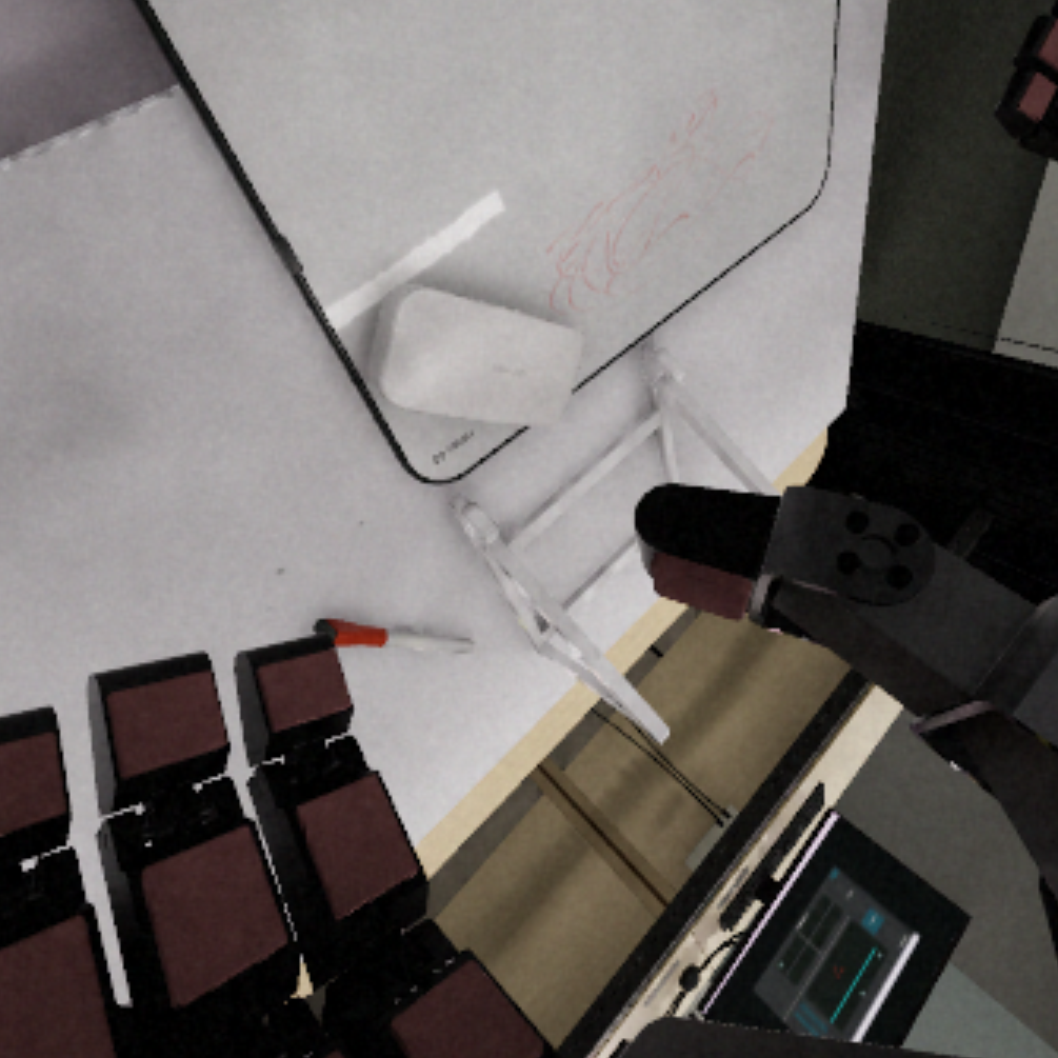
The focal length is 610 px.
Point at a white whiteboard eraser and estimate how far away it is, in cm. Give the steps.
Pixel: (443, 352)
Edges: (460, 416), (489, 303)
Size in the image = sqrt((489 - 460)**2 + (416 - 303)**2) = 117 px
True size ~ 5.5 cm
Distance = focal length * true size / size in the image = 610 * 5.5 / 117 = 28.7 cm
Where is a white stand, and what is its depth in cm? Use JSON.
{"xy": [658, 377], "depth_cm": 42.6}
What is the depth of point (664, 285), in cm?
40.2
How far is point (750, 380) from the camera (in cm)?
54.1
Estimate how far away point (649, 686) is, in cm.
183.7
